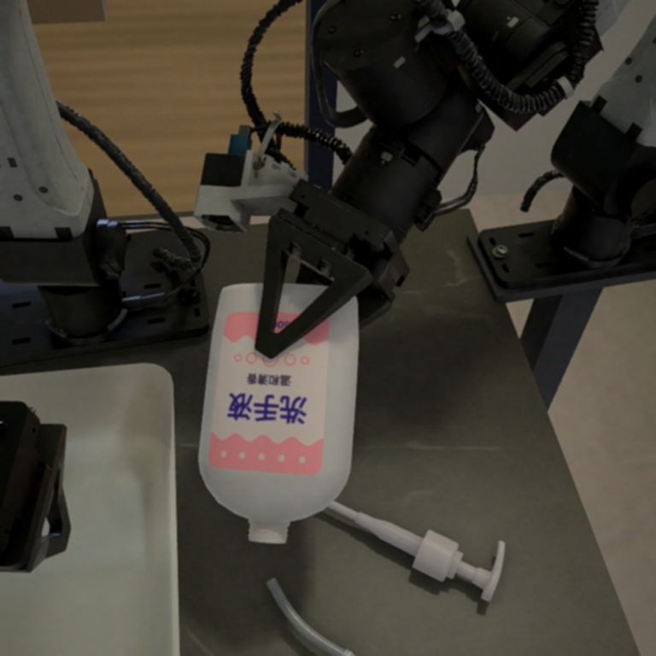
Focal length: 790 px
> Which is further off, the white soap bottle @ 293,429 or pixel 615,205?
pixel 615,205
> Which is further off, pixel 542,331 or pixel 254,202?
pixel 542,331
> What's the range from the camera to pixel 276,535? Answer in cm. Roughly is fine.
47
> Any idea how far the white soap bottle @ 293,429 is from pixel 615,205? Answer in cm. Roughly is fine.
36
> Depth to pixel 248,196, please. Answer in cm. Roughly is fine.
51
